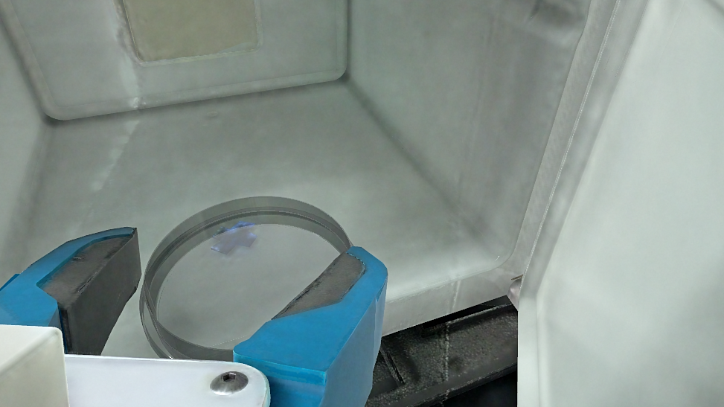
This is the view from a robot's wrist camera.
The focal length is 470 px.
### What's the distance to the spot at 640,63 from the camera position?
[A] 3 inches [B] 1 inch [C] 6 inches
C

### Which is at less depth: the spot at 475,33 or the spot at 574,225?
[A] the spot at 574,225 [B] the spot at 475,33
A

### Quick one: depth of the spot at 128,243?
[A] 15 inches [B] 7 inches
B

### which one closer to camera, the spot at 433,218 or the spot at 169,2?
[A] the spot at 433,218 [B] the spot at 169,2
A

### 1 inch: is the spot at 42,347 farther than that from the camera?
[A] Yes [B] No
A

